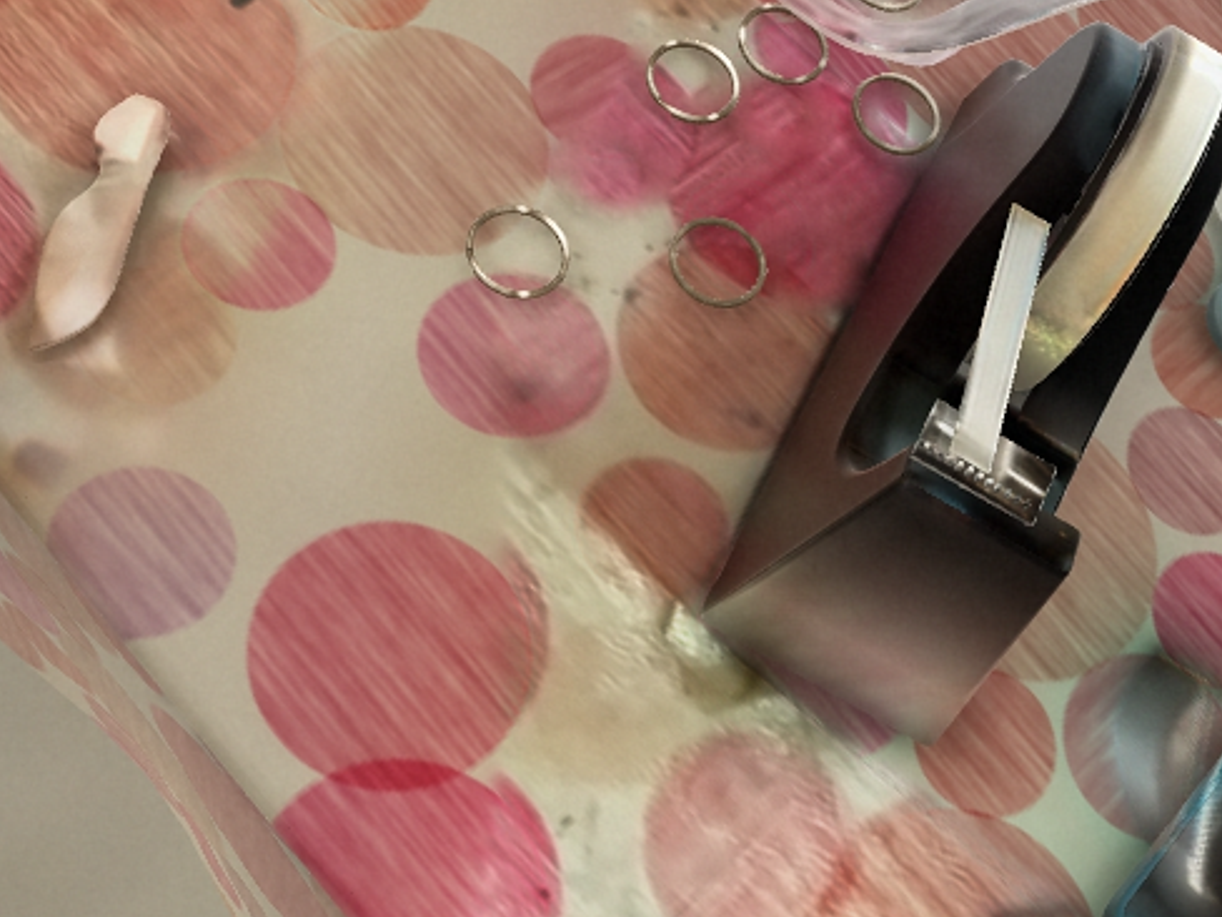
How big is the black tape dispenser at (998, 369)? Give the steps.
Actual size ≈ 15.7 cm
Opposite edges: (832, 693), (1174, 27)
Apparent size = sqrt((1174 - 832)^2 + (693 - 27)^2) = 749 px
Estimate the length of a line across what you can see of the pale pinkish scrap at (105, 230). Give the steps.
Actual size ≈ 1.6 cm
Opposite edges: (60, 214), (130, 239)
Apparent size = sqrt((130 - 60)^2 + (239 - 214)^2) = 74 px
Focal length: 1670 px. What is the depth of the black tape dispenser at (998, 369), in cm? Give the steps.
Depth = focal length * actual size / apparent size = 1670 * 15.7 / 749 = 35.0 cm
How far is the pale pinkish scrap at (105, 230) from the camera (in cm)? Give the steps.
Depth = focal length * actual size / apparent size = 1670 * 1.6 / 74 = 36.1 cm
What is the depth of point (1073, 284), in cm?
33.1
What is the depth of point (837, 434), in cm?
35.9
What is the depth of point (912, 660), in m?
0.351
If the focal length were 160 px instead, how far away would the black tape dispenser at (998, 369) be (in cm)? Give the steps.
Depth = focal length * actual size / apparent size = 160 * 15.7 / 749 = 3.4 cm
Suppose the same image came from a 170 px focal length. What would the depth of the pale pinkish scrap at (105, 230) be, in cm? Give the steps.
Depth = focal length * actual size / apparent size = 170 * 1.6 / 74 = 3.7 cm
